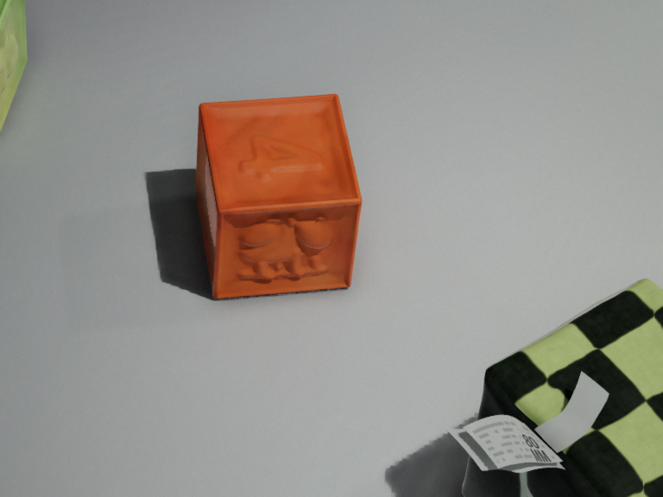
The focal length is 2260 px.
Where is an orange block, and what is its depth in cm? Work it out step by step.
Location: (287, 200)
Opposite edges: (270, 98), (287, 292)
Size in the image = √((287 - 270)² + (292 - 98)²) = 195 px
Actual size ≈ 7.4 cm
Distance = focal length × actual size / size in the image = 2260 × 7.4 / 195 = 85.8 cm
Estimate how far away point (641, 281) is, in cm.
78.0
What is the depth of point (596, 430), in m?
0.735
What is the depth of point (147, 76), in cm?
92.9
